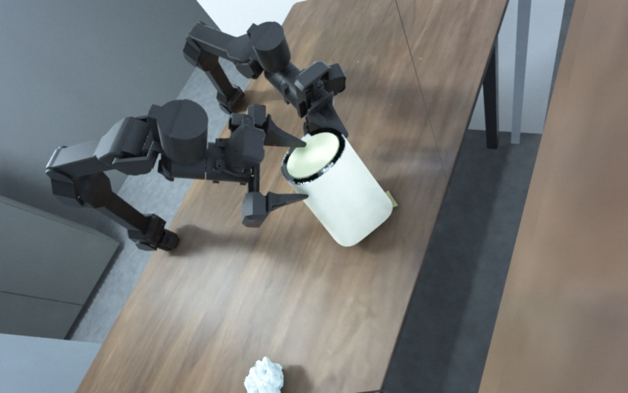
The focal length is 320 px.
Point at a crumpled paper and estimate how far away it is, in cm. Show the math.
Pixel: (267, 371)
Edge pixels: (248, 374), (283, 374)
Size in pixels = 283 - 248 = 35 px
Real size ≈ 6.3 cm
Depth = focal length × real size / size in pixels = 320 × 6.3 / 35 = 57.6 cm
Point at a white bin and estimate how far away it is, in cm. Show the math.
Pixel: (346, 209)
Edge pixels: (308, 207), (363, 163)
Size in pixels = √((363 - 308)² + (207 - 163)²) = 70 px
Real size ≈ 11.6 cm
Depth = focal length × real size / size in pixels = 320 × 11.6 / 70 = 53.0 cm
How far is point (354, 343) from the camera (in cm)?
57.2
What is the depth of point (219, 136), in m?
1.05
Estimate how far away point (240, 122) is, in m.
0.43
